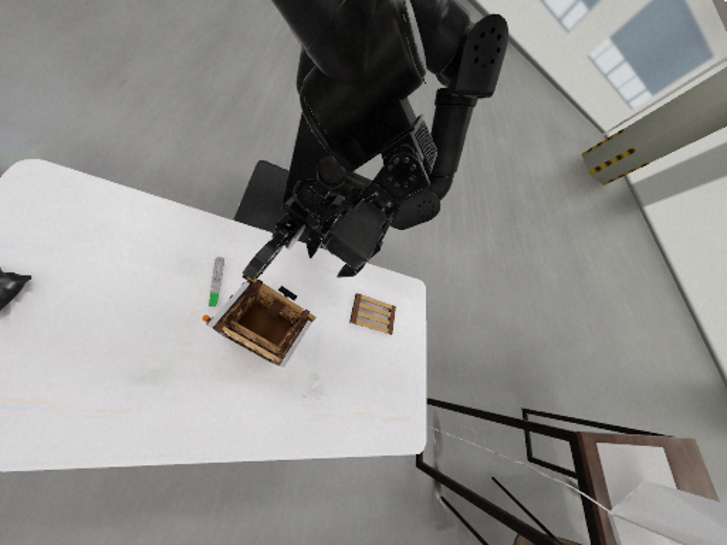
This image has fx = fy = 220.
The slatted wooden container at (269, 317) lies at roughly 58.9 cm from the camera.
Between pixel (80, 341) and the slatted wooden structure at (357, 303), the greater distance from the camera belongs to the slatted wooden structure at (357, 303).
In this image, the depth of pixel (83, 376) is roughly 45.4 cm.
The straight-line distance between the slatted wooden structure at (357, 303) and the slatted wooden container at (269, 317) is 28.9 cm.
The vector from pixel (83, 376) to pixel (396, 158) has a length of 72.7 cm.
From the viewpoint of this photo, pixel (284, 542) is 105.1 cm away.
